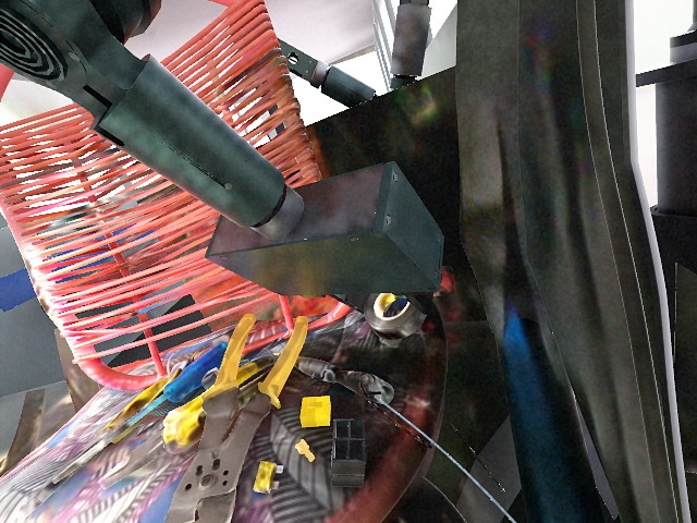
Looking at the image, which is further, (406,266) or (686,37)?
(686,37)

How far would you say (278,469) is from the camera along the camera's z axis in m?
0.226

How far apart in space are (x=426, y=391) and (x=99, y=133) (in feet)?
0.887

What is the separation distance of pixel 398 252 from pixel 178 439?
0.239 m

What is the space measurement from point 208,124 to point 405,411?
242 mm

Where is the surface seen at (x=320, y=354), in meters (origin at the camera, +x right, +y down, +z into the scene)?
(-0.029, 0.099, 0.345)

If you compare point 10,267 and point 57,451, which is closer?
point 57,451

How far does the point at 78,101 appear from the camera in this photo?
0.440ft

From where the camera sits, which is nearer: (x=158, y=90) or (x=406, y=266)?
(x=158, y=90)

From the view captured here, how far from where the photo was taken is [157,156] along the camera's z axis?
140 millimetres

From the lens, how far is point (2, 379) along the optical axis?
3.582 ft

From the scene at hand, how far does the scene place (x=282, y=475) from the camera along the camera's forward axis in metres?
0.225

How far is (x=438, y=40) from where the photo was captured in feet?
2.344

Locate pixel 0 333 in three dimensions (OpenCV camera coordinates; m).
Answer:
(-1.196, 0.249, 1.120)

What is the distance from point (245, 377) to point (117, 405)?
23.2 centimetres

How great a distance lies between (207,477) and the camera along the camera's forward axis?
22.0 centimetres

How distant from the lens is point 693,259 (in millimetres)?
392
